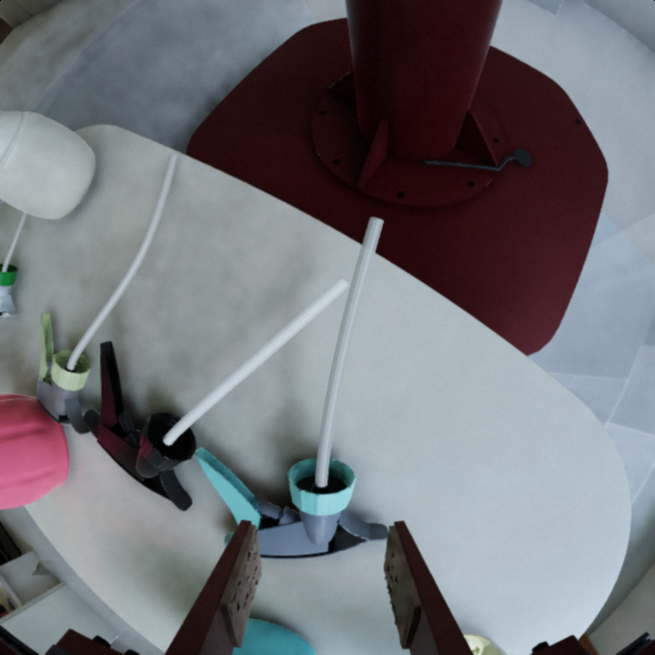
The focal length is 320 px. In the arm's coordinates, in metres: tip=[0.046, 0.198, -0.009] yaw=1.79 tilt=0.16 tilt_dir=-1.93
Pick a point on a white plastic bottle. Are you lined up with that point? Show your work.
White plastic bottle: pixel (30, 170)
Where the gripper would land: (334, 506)
Error right in the picture: about -0.213 m
Error up in the picture: about 0.193 m
Picture right, in the arm's axes = (cos(yaw), sin(yaw)) = (cos(1.79), sin(1.79)) = (-0.217, 0.976)
Picture up, in the arm's axes = (-sin(yaw), cos(yaw)) = (-0.976, -0.217)
Move = error right * picture right + error up * picture up = -0.213 * (-0.217, 0.976) + 0.193 * (-0.976, -0.217) = (-0.142, -0.250) m
Target = tip + move = (0.046, 0.198) + (-0.142, -0.250) = (-0.096, -0.052) m
Length of the move = sqrt((-0.142)^2 + (-0.250)^2) = 0.288 m
Lined up (within 0.02 m)? 0.288 >= 0.02, so no
